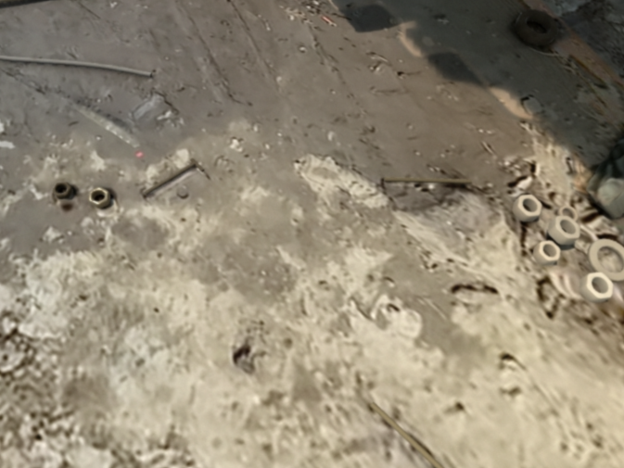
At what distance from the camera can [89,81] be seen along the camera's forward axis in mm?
554

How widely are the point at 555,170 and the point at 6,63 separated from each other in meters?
0.61

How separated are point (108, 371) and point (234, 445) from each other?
0.12 meters

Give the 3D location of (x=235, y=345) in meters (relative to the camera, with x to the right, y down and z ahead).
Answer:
(-0.067, 0.098, 0.449)

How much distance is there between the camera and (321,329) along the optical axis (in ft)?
1.53

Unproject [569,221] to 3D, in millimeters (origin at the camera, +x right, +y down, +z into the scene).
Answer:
(262, -12, 527)

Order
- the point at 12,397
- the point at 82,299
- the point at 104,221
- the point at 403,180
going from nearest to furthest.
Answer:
the point at 12,397, the point at 82,299, the point at 104,221, the point at 403,180

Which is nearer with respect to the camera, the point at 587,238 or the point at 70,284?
the point at 70,284

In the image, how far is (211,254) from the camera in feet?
1.59

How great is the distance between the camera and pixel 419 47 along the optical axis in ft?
2.11

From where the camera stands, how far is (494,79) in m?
0.64

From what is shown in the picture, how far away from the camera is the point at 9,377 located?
1.356 ft

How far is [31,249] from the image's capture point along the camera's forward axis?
463mm

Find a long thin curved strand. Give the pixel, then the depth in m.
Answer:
[88,63], 0.557 m

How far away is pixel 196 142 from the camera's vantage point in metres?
0.54

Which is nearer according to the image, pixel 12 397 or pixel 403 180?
pixel 12 397

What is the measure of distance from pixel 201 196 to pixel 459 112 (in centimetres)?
31.5

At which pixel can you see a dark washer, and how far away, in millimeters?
(542,17), 683 millimeters

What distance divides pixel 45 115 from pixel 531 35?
1.915 ft
